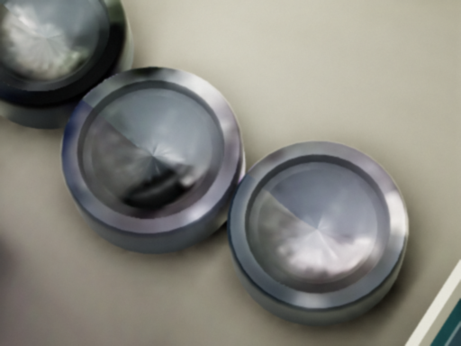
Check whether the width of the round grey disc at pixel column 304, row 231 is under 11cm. Yes
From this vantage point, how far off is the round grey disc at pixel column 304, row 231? Roughly 40.9cm from the viewpoint.
